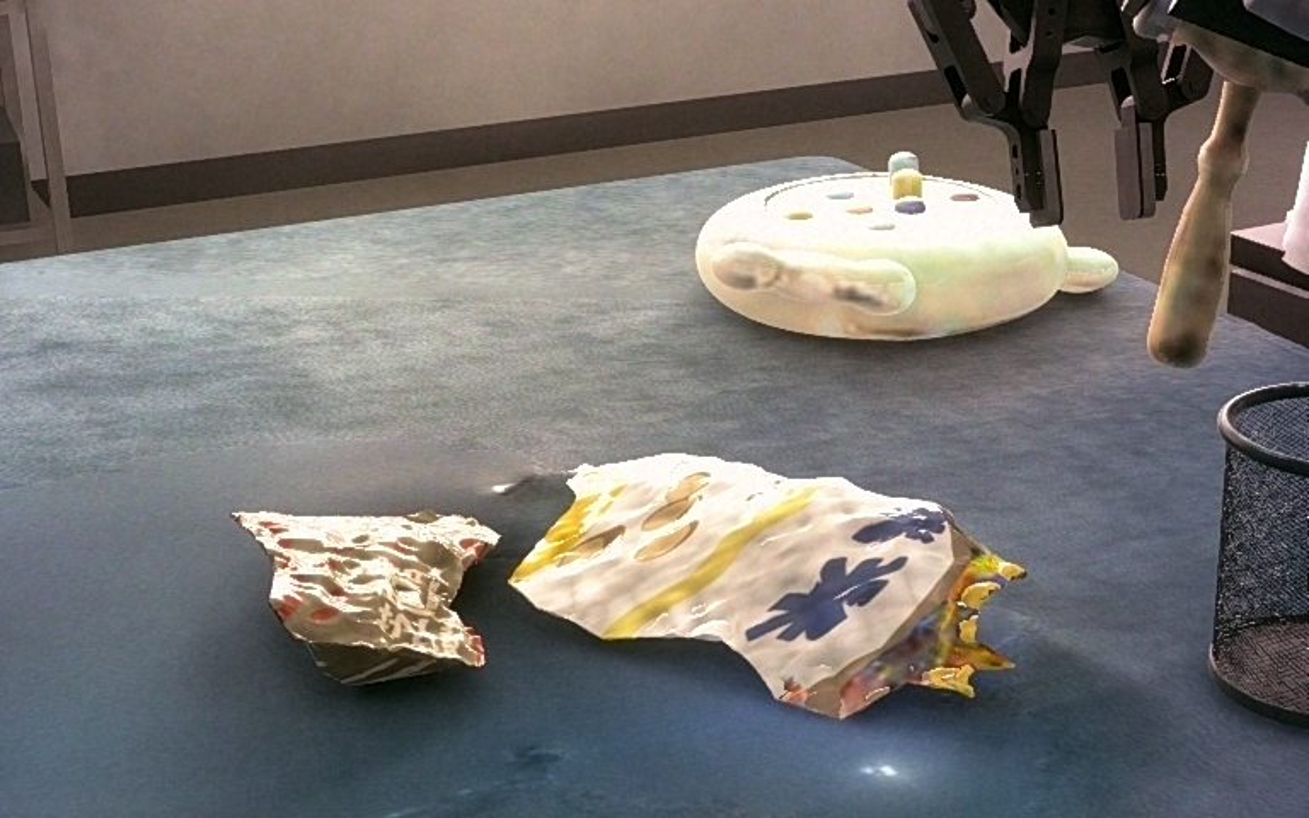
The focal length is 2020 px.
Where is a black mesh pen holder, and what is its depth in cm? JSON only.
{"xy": [1251, 677], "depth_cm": 72.7}
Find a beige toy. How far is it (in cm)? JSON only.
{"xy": [1185, 309], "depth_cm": 70.8}
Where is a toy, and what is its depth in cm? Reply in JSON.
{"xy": [829, 273], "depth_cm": 105.5}
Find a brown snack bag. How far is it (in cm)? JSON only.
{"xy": [380, 576], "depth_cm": 75.5}
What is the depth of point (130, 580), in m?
0.835
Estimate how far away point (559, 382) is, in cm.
105.1
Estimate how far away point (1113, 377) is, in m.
1.038
